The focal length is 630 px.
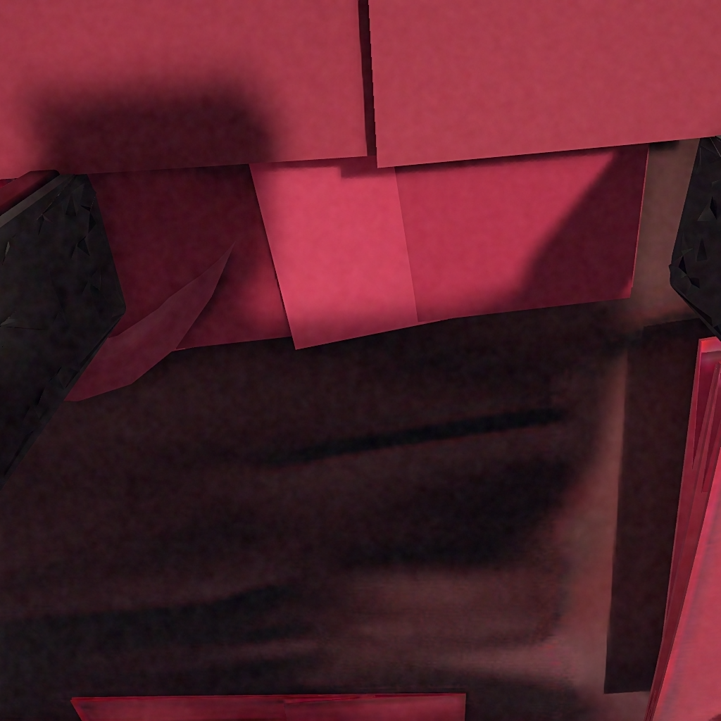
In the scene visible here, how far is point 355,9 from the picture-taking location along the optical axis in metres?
0.074

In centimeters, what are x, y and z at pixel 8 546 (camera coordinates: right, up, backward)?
(-9.9, -5.2, -17.8)

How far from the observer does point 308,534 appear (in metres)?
0.173

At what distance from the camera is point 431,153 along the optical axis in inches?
3.05

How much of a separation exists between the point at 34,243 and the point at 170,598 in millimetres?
146

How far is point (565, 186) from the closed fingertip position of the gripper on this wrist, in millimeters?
33

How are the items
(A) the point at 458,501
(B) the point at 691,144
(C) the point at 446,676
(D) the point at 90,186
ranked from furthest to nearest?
(C) the point at 446,676, (A) the point at 458,501, (B) the point at 691,144, (D) the point at 90,186

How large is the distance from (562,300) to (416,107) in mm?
54

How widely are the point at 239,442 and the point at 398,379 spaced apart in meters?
0.043

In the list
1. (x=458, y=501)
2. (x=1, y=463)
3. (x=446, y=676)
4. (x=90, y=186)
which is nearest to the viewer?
(x=1, y=463)

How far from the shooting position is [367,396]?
0.481 ft

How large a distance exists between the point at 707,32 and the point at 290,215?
6.1cm

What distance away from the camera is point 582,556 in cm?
17.6

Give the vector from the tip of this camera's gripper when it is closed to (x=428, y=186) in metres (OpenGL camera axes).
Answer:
(0.007, 0.009, -0.013)

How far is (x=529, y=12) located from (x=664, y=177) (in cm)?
6.0

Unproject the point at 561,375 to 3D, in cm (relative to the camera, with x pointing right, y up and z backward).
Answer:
(4.5, -0.3, -14.3)

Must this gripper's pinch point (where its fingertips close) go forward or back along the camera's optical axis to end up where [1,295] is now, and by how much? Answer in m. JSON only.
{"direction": "back", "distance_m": 0.024}

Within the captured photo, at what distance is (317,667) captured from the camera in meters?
0.209

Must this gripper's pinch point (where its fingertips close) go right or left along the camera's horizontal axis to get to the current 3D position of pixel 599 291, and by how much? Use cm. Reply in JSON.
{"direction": "right", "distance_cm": 3.9}

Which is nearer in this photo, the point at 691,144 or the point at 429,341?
the point at 691,144

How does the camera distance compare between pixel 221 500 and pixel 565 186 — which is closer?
pixel 565 186

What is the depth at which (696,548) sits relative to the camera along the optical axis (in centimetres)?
13.4

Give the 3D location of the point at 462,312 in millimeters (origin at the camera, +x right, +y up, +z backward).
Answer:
(19, 9, -117)

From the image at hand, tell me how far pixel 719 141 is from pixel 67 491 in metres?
0.162

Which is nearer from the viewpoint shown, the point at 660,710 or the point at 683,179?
the point at 683,179

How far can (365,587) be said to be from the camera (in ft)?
0.609

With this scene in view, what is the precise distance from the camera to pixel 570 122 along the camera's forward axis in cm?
7.7
